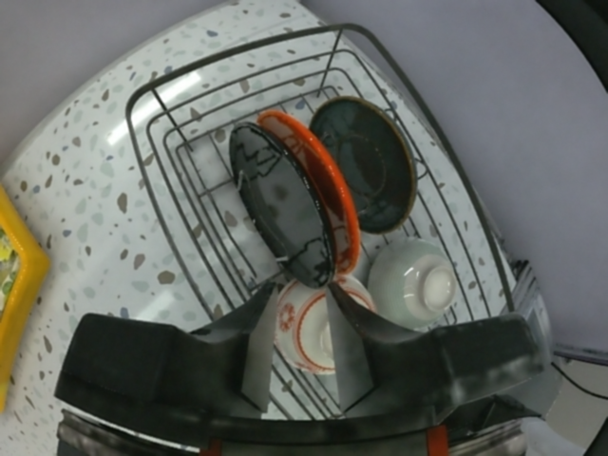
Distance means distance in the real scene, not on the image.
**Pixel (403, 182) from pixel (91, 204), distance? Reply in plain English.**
Straight-line distance, pixel (403, 182) to pixel (91, 204): 0.342 m.

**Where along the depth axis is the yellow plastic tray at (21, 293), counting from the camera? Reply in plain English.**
From where the picture was taken, the yellow plastic tray at (21, 293) is about 0.164 m away.

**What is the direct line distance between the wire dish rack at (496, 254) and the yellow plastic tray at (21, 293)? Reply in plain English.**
The vector from the wire dish rack at (496, 254) to the yellow plastic tray at (21, 293) has a length of 0.518 m.

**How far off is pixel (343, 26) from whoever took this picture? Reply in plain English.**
Pixel (343, 26) sits 0.214 m from the camera.

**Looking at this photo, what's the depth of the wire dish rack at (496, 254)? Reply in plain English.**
The wire dish rack at (496, 254) appears at a camera distance of 0.227 m.

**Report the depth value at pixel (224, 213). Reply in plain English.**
The range from the camera to pixel (224, 213) is 0.283 m.

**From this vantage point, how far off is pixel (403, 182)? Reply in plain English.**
In this image, the depth of pixel (403, 182) is roughly 0.216 m.

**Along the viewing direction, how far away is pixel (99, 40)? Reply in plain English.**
From where the picture was taken, pixel (99, 40) is about 0.223 m away.

